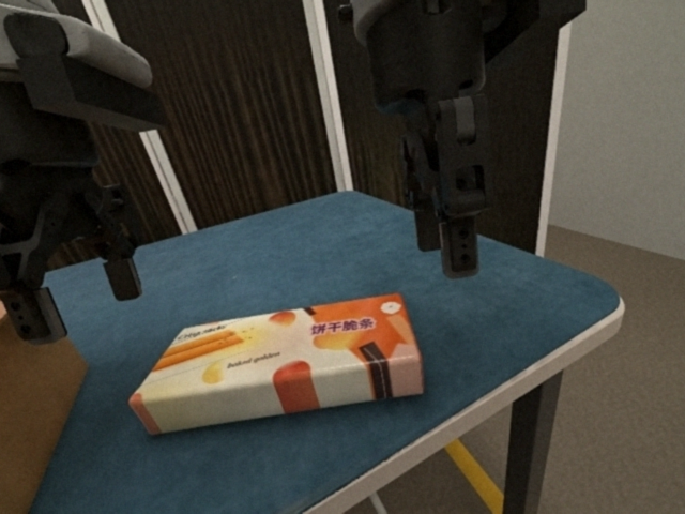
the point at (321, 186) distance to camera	930 millimetres.
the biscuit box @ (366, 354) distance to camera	241 millimetres.
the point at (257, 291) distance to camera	450 millimetres.
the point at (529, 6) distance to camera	171 millimetres.
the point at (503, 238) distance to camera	910 millimetres.
